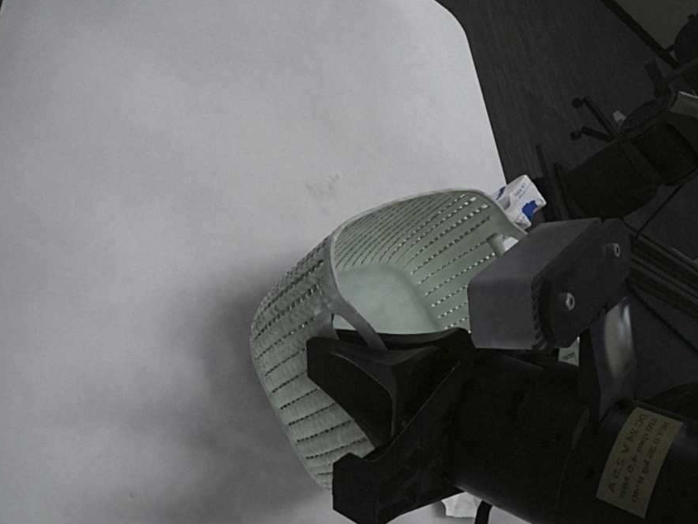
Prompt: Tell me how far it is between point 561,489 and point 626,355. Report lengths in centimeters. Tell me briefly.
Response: Straight line: 5.4 cm.

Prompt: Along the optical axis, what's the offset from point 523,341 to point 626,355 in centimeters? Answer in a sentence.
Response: That's about 4.2 cm.

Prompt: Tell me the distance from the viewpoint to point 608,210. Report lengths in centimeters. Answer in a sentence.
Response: The depth is 89.4 cm.

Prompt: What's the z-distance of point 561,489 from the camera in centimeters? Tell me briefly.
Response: Approximately 23.4 cm.

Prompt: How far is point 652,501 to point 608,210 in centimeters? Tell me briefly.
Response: Estimated: 73.4 cm.

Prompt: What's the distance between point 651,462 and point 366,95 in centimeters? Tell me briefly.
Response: ~57.7 cm

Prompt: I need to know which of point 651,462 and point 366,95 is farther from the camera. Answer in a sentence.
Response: Point 366,95 is deeper.

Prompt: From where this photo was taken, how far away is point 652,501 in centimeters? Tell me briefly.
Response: Approximately 21.6 cm.

